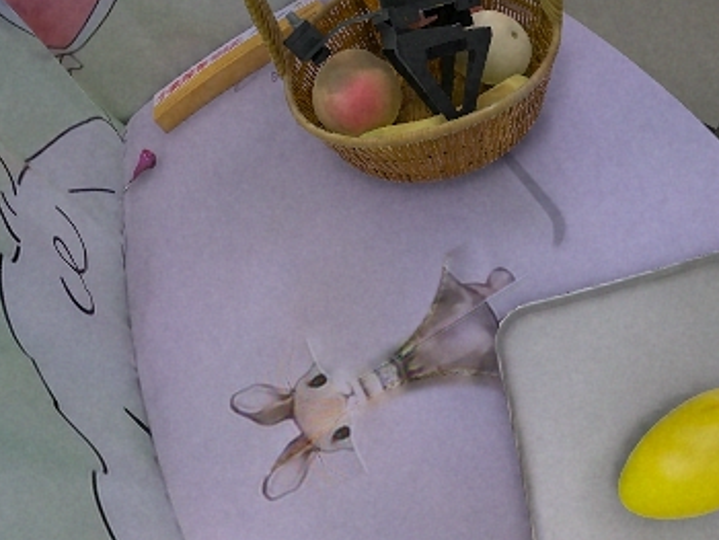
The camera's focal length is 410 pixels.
lens-to-woven wicker basket at x=455, y=163 distance: 30.8 centimetres
viewer distance to the noodle box at x=210, y=70: 49.9 centimetres
depth margin the point at x=545, y=292 over the point at x=658, y=467: 11.5 centimetres
